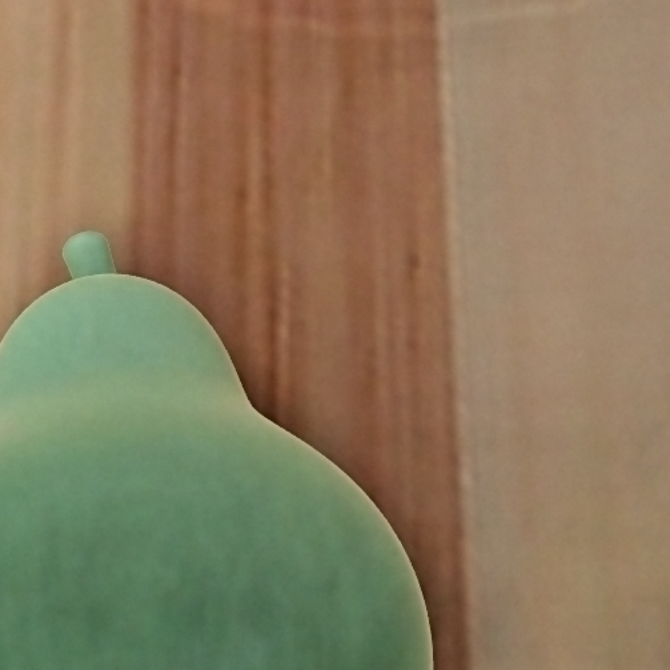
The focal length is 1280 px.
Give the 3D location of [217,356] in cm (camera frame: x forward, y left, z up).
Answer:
(10.3, 0.9, -0.2)

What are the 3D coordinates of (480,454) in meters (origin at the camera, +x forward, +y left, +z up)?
(0.118, -0.013, -0.011)

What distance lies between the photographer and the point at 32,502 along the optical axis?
7.7 centimetres

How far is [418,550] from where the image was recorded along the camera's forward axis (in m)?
0.115

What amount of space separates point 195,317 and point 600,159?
4.7 centimetres

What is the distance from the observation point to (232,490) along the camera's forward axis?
0.078 meters

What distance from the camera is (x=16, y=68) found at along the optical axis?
12.8cm

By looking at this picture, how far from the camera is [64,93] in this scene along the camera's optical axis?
127 mm

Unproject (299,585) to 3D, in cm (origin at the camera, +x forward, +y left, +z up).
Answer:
(7.7, 0.2, -1.5)

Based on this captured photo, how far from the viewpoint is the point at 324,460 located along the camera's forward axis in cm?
8.8

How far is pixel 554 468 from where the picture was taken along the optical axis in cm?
11.8

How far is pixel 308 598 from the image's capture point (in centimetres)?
7.7

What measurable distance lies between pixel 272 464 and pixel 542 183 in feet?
0.182

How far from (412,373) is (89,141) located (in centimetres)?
3.9

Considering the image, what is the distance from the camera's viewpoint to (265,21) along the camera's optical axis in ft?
0.428

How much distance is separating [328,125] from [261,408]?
0.097ft
